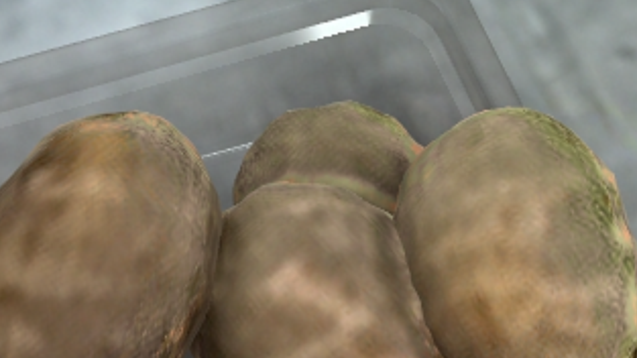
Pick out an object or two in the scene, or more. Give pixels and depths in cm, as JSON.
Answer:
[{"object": "root vegetable", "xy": [308, 279], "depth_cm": 33.1}]

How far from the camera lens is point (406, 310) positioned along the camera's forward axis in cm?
33.2

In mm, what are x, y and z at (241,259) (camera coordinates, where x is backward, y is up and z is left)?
(-336, -13, 12)

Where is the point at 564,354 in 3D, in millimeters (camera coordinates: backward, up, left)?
(-328, -27, -38)

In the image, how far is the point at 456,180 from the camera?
0.333 metres

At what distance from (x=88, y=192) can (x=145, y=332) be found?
2.3cm

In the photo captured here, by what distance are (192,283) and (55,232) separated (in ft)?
0.078

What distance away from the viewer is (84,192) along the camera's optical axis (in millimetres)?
323

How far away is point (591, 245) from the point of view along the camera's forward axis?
330 mm

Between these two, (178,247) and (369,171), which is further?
(369,171)

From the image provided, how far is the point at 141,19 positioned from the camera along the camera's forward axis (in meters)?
0.399

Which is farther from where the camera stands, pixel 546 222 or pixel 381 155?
pixel 381 155

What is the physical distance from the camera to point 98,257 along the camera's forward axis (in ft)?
1.047

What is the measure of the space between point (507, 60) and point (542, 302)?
0.237 feet

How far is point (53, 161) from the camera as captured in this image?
32.8cm

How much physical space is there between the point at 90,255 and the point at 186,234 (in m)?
0.017

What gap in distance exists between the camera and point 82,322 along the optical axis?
317mm

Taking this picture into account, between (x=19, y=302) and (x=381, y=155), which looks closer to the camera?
(x=19, y=302)
